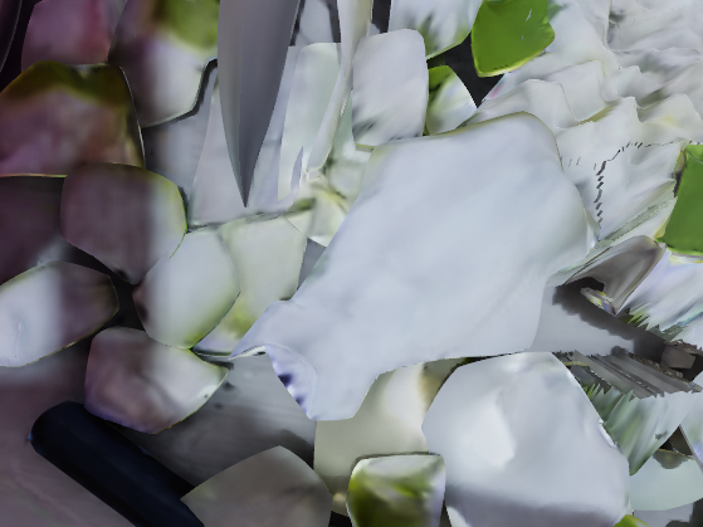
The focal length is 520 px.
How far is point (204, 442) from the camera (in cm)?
20.0
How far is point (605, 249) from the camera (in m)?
0.143
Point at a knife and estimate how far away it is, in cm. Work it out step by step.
Pixel: (244, 72)
Edge pixels: (220, 0), (296, 18)
Span in the image = sqrt((296 - 220)**2 + (18 - 0)**2) = 78 px
Physical span ~ 2.6 cm
Depth = focal length * physical span / span in the image = 520 * 2.6 / 78 = 17.3 cm
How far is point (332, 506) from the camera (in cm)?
17.5
